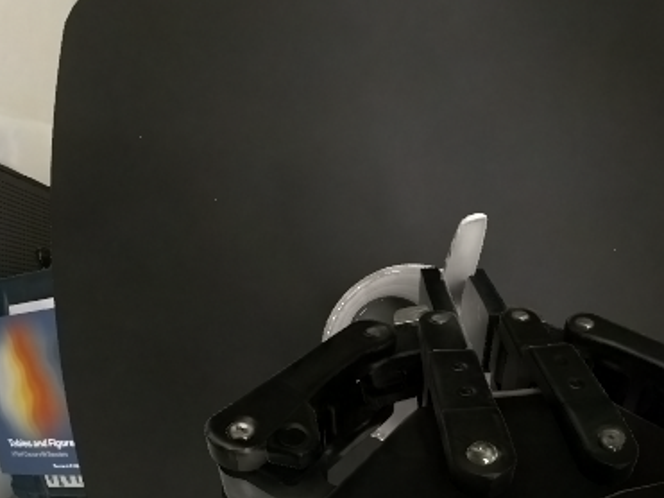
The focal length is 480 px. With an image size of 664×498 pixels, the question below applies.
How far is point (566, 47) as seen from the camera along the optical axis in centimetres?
36.7

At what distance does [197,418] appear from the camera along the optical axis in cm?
33.8

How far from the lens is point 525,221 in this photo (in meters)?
0.35

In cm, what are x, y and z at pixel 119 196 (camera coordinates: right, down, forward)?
(-17.4, -4.2, 36.3)

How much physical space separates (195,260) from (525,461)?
311 millimetres

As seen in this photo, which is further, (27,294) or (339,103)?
(27,294)

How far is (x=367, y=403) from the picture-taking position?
0.13 m

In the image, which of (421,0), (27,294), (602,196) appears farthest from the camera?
(27,294)

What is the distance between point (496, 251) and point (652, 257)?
14.5cm

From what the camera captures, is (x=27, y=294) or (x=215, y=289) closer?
(x=215, y=289)

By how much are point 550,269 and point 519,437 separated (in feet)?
0.96

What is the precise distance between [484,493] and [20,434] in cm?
73.6

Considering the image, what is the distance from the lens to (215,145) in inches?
14.38

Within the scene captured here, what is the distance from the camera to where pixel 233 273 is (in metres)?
0.35

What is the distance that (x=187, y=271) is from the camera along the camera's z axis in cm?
35.3

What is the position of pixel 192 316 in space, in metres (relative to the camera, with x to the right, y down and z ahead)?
(-0.105, 0.050, 0.348)

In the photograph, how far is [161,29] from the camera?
383 mm
